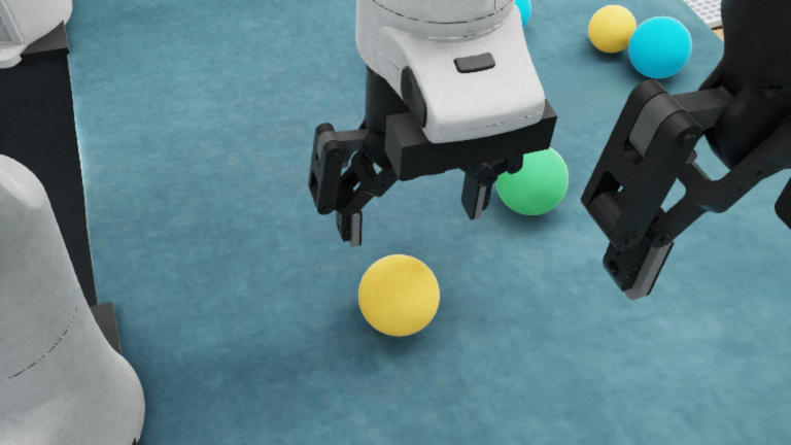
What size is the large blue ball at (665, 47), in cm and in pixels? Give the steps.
Actual size ≈ 6.2 cm
Opposite edges: (628, 47), (691, 47)
Size in pixels = 691 − 628 = 63 px
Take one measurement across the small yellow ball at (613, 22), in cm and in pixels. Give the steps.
Actual size ≈ 4.9 cm
Opposite edges: (601, 50), (621, 6)
Size in pixels = √((621 − 601)² + (50 − 6)²) = 48 px
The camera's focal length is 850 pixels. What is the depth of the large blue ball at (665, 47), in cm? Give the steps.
Depth = focal length × actual size ÷ size in pixels = 850 × 6.2 ÷ 63 = 83.7 cm
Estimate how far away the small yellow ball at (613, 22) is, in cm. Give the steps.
Depth = focal length × actual size ÷ size in pixels = 850 × 4.9 ÷ 48 = 86.8 cm
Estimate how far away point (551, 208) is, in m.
0.734
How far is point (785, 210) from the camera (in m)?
0.384
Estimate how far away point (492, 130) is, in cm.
43.8
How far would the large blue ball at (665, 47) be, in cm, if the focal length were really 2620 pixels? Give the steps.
Depth = focal length × actual size ÷ size in pixels = 2620 × 6.2 ÷ 63 = 257.8 cm
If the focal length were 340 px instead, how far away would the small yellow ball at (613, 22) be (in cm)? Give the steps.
Depth = focal length × actual size ÷ size in pixels = 340 × 4.9 ÷ 48 = 34.7 cm
